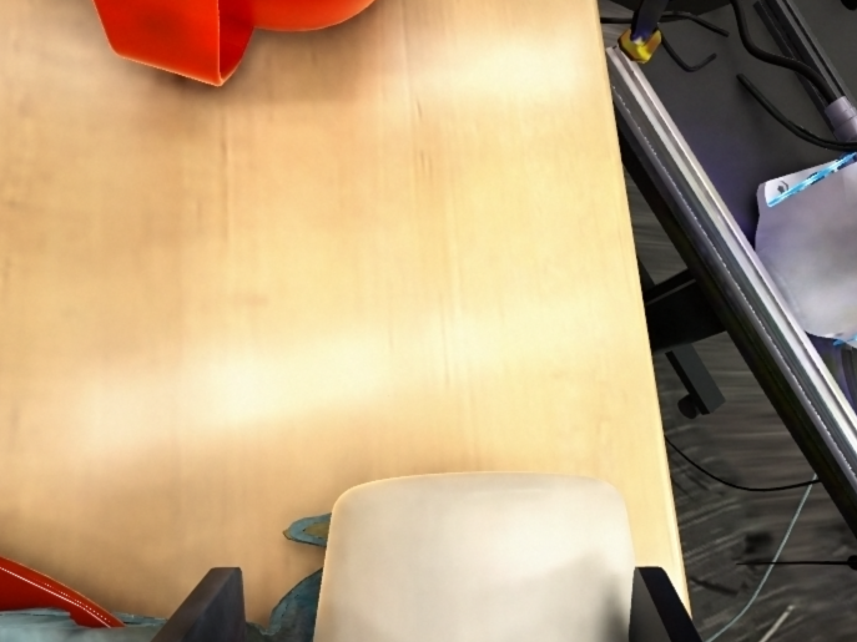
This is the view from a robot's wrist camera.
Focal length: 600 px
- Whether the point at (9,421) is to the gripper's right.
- no
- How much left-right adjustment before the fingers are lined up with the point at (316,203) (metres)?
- 0.051 metres left
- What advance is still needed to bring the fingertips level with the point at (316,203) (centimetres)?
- 9.2 centimetres
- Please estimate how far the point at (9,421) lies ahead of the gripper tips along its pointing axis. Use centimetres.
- 3.0 centimetres
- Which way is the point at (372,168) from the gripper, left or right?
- left
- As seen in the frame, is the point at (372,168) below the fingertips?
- no
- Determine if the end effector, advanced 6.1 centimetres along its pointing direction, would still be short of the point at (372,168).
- yes
